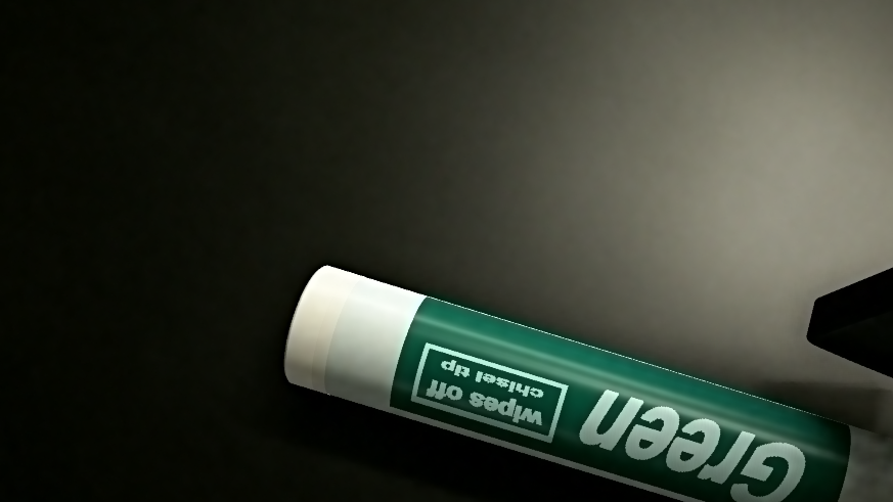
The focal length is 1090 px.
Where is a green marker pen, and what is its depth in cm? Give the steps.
Location: (796, 463)
Opposite edges: (593, 474), (628, 357)
Size in the image = sqrt((628 - 593)^2 + (474 - 357)^2) = 122 px
Physical size: about 1.8 cm
Depth = focal length * physical size / size in the image = 1090 * 1.8 / 122 = 16.1 cm
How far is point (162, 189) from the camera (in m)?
0.18
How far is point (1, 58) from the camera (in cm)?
19.1
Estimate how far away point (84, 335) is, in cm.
17.4
